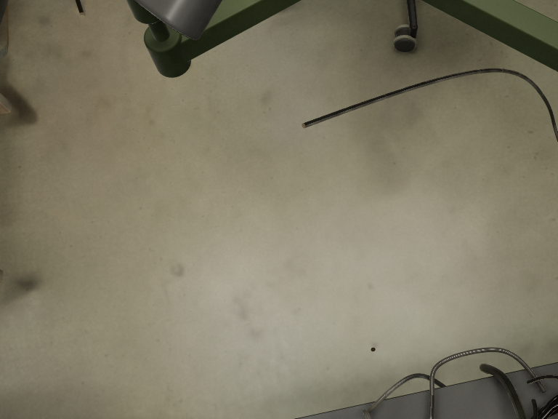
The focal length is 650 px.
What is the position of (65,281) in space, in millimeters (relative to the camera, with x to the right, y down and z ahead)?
(-555, 188, 1699)

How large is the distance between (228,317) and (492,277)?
655 mm

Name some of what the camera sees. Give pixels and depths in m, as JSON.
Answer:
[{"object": "thick cable", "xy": [512, 396], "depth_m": 0.684}]

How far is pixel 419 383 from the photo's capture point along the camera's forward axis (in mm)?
1521

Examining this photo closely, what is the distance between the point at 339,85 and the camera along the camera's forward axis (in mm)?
1818

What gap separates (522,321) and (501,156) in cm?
42.9

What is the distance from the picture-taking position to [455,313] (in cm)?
156.7

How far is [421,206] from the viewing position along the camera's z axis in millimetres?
1670

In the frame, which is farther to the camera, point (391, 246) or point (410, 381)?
point (391, 246)

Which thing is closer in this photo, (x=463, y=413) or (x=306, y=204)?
(x=463, y=413)

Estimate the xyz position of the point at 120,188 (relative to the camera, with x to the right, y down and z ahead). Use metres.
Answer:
(-0.430, -0.058, 1.777)

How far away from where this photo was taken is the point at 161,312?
1644mm

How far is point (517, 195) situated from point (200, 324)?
0.862 metres

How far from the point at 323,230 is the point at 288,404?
0.439 metres

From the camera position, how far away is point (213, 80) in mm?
1866

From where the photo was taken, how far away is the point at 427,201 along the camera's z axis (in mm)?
1673

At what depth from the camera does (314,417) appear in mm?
738

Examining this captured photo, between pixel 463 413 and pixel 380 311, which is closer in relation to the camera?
pixel 463 413
